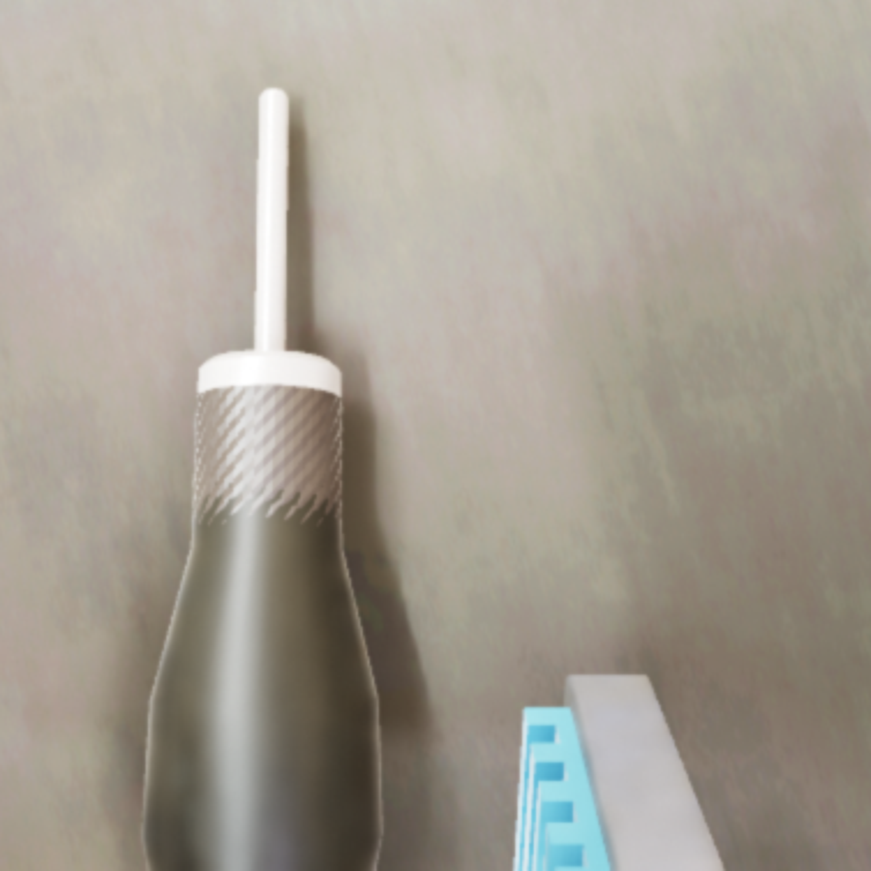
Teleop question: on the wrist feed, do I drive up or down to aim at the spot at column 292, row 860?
Down.

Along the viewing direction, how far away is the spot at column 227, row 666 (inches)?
4.6 in.

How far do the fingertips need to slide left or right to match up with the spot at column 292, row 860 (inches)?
Right by 0.1 in.

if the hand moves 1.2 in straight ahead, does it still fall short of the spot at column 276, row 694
Nope.

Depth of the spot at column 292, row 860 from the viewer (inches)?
4.4 in.

